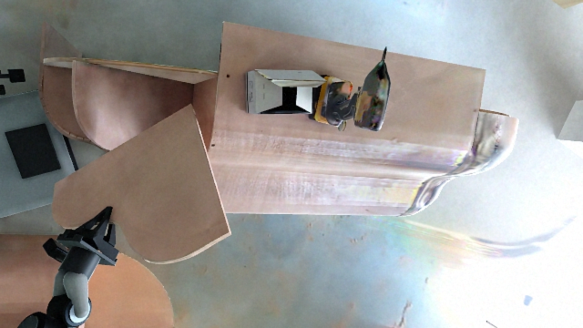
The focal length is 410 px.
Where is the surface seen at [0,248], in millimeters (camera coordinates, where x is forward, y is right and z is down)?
(1713, -1208, 350)

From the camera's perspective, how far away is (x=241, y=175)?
45.52 inches

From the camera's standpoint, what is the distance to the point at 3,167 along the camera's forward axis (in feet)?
5.502

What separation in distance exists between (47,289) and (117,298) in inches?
14.32

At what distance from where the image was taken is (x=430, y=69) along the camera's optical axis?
1.095 meters

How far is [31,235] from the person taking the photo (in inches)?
74.86

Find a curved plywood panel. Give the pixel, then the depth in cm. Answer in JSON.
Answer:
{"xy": [176, 165], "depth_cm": 84.5}

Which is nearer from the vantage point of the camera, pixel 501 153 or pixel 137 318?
pixel 501 153

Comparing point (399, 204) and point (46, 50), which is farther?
point (399, 204)

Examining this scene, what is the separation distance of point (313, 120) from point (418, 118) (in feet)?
1.006

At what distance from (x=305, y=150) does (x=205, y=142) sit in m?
0.250

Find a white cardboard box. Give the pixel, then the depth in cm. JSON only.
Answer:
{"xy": [271, 91], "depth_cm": 86.1}

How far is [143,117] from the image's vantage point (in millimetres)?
1112

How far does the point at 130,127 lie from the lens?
1075 millimetres

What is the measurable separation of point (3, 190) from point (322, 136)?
1.432 metres

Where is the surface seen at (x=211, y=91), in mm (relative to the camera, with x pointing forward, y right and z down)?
(982, -190, -172)

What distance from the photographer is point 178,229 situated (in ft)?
2.385

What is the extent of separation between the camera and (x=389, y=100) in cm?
106.7

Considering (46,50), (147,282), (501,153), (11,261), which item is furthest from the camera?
(147,282)
